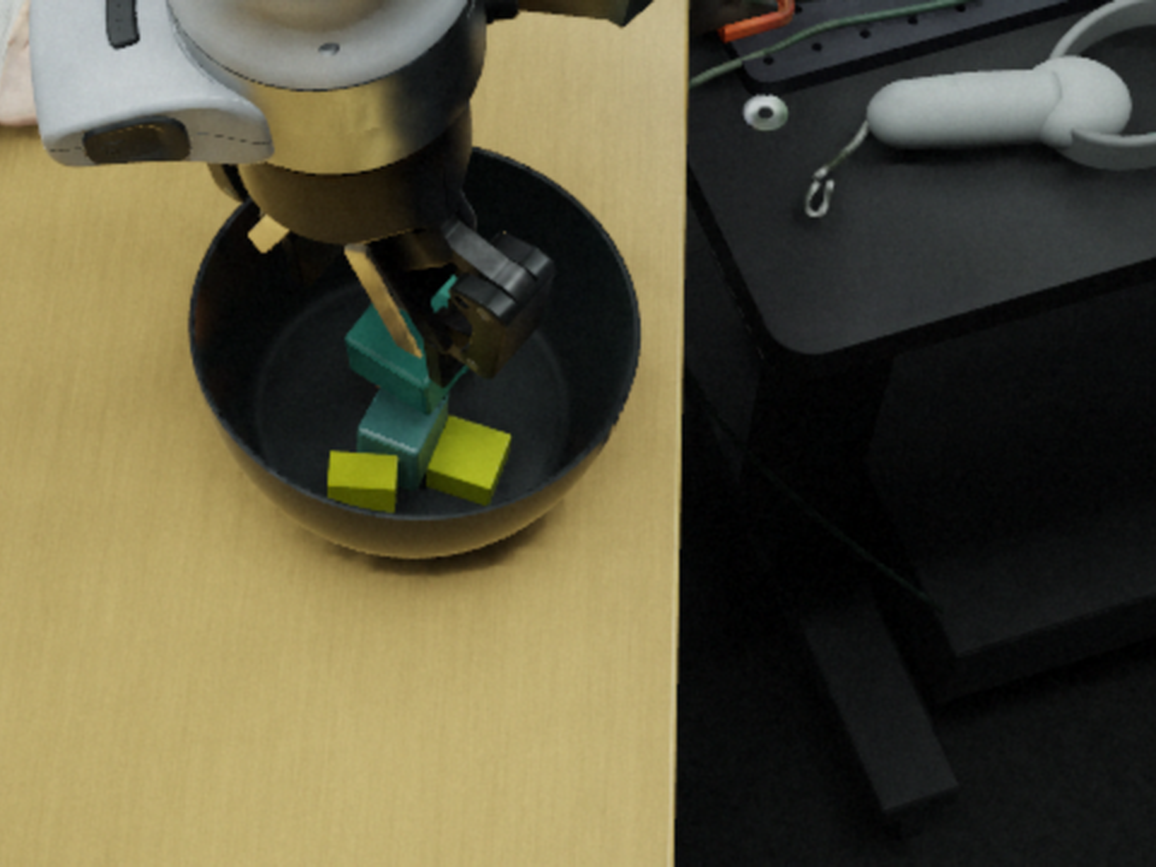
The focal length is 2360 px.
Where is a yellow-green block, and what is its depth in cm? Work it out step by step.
Position in the image: (473, 475)
Edge pixels: (456, 495), (480, 423)
Apparent size = sqrt((480 - 456)^2 + (495 - 423)^2) = 76 px
True size: about 3.0 cm
Distance from the camera = focal length * true size / apparent size = 2360 * 3.0 / 76 = 93.2 cm
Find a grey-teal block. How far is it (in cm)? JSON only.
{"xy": [391, 417], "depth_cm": 90.4}
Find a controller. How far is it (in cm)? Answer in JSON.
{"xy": [983, 114], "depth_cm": 110.6}
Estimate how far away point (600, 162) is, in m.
1.013
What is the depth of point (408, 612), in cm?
90.3
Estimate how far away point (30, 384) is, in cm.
94.8
